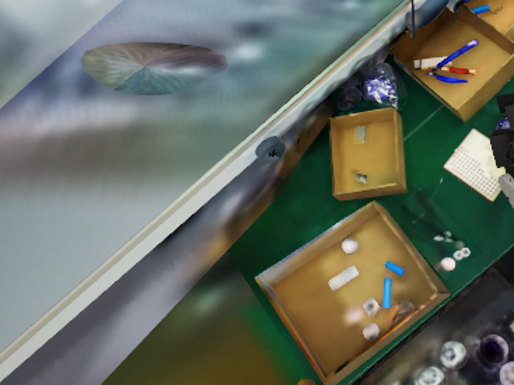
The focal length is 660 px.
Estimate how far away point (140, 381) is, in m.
1.513
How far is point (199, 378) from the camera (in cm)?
146.4
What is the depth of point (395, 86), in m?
1.539
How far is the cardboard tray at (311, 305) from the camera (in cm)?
137.7
